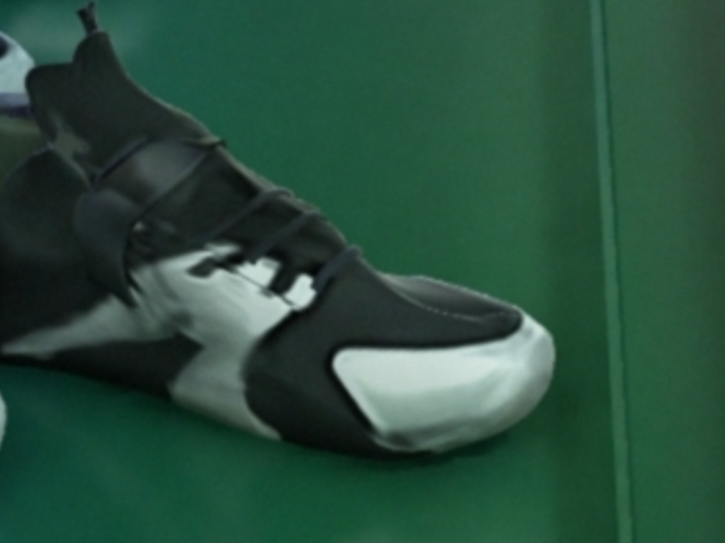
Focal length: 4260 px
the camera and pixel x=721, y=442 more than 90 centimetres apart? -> yes
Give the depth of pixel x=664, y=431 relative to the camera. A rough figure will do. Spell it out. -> one hundred thirty-six centimetres
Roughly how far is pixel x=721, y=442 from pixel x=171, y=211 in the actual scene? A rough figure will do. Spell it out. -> twenty centimetres
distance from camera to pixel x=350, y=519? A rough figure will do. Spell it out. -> one hundred thirty-nine centimetres
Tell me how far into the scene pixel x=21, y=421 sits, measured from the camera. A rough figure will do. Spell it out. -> one hundred forty-four centimetres
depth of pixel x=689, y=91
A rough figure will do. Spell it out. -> one hundred fifty-eight centimetres
